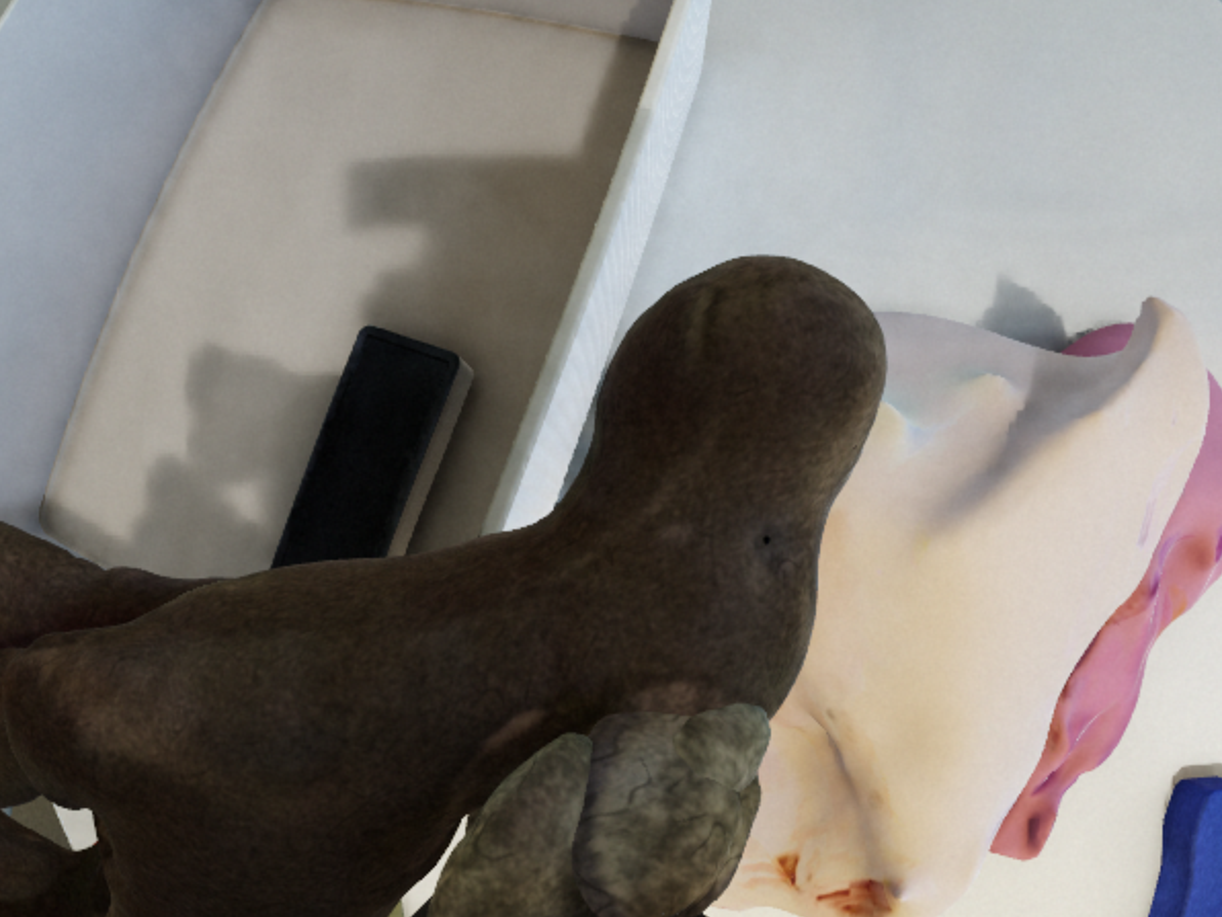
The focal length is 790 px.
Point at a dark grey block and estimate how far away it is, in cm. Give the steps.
Position in the image: (382, 462)
Opposite edges: (315, 443), (430, 487)
Span in the image = √((430 - 315)² + (487 - 443)²) = 123 px
True span ≈ 5.4 cm
Depth = focal length · true span / span in the image = 790 · 5.4 / 123 = 34.7 cm
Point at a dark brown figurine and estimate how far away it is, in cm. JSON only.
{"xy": [728, 464], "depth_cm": 10.1}
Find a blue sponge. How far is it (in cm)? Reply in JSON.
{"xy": [1210, 835], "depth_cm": 23.8}
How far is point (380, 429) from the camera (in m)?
0.338
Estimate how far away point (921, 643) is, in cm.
22.1
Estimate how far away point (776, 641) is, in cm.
10.0
